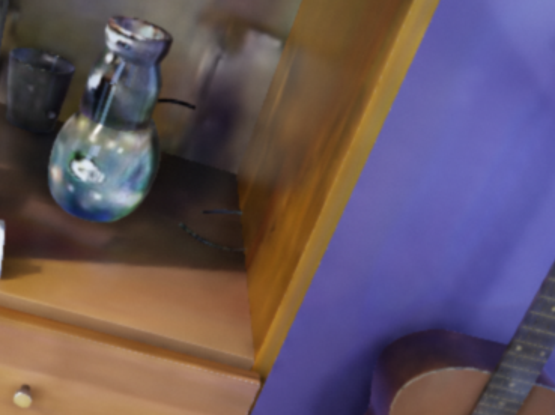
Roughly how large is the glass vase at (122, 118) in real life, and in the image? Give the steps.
Real size ≈ 18.3 cm
Opposite edges: (78, 218), (163, 28)
Apparent size = √((163 - 78)² + (218 - 28)²) = 208 px
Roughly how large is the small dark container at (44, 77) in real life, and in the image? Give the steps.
Real size ≈ 9.3 cm
Opposite edges: (37, 132), (42, 51)
Apparent size = √((42 - 37)² + (132 - 51)²) = 81 px
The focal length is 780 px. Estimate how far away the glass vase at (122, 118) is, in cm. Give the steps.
Depth = focal length × real size / apparent size = 780 × 18.3 / 208 = 68.6 cm
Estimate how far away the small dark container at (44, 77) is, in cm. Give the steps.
Depth = focal length × real size / apparent size = 780 × 9.3 / 81 = 89.6 cm
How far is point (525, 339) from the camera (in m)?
0.943
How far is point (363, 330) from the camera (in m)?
1.103
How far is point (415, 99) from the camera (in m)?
0.933
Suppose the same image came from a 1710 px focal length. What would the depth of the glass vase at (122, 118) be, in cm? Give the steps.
Depth = focal length × real size / apparent size = 1710 × 18.3 / 208 = 150.4 cm
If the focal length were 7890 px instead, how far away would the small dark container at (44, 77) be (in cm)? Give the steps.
Depth = focal length × real size / apparent size = 7890 × 9.3 / 81 = 905.9 cm
